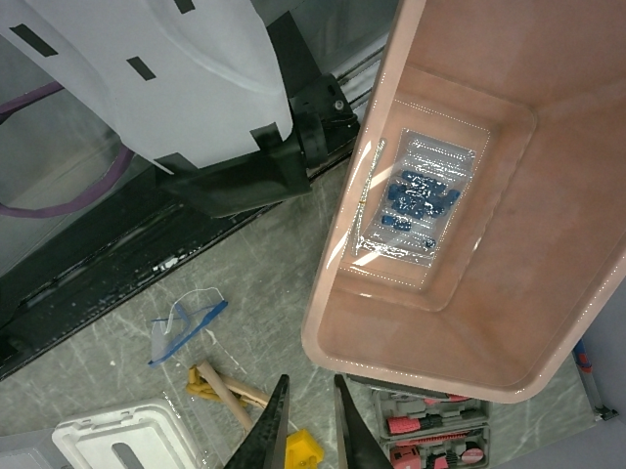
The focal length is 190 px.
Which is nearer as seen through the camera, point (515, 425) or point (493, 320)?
point (493, 320)

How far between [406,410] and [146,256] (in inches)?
19.54

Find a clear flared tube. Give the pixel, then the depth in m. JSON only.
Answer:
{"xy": [208, 455], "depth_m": 0.353}

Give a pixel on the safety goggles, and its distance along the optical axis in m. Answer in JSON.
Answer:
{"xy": [210, 302], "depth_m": 0.275}

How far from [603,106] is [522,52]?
0.087 meters

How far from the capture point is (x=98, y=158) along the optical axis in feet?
0.803

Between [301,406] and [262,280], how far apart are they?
26.4cm

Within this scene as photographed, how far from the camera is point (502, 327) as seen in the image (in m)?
0.194

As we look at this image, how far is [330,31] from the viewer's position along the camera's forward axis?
21.9 centimetres

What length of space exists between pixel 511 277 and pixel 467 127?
0.185m

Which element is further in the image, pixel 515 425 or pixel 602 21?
pixel 515 425

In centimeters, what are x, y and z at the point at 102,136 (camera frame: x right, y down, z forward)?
(-26.1, -12.2, 23.9)

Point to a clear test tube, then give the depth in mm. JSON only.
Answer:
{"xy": [205, 423], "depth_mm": 338}

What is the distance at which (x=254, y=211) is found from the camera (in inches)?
10.47

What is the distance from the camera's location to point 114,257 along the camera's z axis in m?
0.277

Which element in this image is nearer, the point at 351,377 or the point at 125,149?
the point at 125,149

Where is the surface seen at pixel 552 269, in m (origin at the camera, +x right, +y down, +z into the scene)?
(0.210, 0.031, 0.169)

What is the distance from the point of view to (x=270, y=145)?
3.20 inches

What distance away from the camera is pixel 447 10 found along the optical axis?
0.449 feet

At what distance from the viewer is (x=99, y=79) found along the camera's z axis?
49mm

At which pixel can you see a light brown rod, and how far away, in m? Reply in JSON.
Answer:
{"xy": [229, 398], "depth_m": 0.315}
